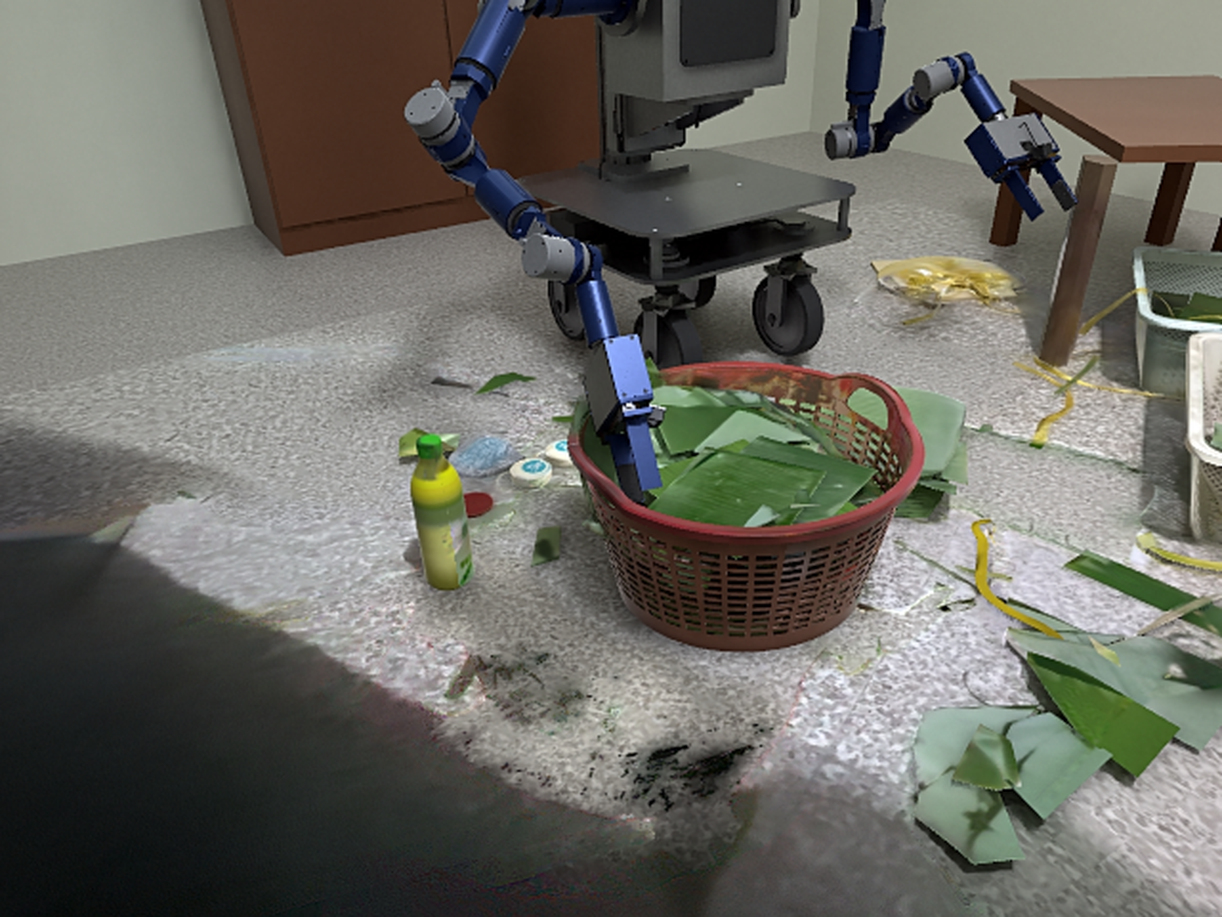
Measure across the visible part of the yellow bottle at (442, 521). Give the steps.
Real size ≈ 6.9 cm
Edges: (416, 526), (467, 518)
Apparent size = sqrt((467 - 416)^2 + (526 - 518)^2) = 52 px
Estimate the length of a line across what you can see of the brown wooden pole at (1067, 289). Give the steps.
Real size ≈ 41.0 cm
Edges: (1049, 364), (1101, 155)
Apparent size = sqrt((1101 - 1049)^2 + (364 - 155)^2) = 215 px
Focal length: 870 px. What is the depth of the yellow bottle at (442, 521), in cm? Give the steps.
Distance = focal length * real size / apparent size = 870 * 6.9 / 52 = 115.4 cm
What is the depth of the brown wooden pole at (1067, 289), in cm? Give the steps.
Distance = focal length * real size / apparent size = 870 * 41.0 / 215 = 165.9 cm
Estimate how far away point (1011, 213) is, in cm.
243.1
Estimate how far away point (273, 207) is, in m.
2.58
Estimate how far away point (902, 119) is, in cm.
170.8
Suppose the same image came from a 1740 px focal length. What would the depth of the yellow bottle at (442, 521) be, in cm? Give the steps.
Distance = focal length * real size / apparent size = 1740 * 6.9 / 52 = 230.9 cm
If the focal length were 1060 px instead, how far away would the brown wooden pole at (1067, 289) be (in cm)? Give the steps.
Distance = focal length * real size / apparent size = 1060 * 41.0 / 215 = 202.1 cm
